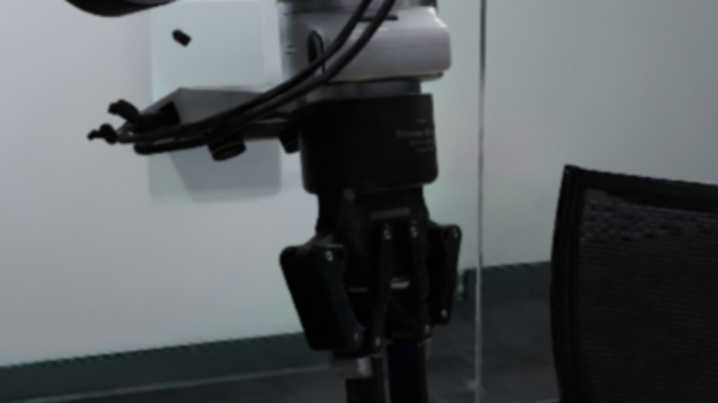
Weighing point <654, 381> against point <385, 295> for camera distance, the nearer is point <385, 295>.
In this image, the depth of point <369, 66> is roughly 68 centimetres.
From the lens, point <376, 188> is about 74 centimetres away.
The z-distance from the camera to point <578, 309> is 188 centimetres.
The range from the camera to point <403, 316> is 79 centimetres.
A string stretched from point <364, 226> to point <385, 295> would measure 4 centimetres.
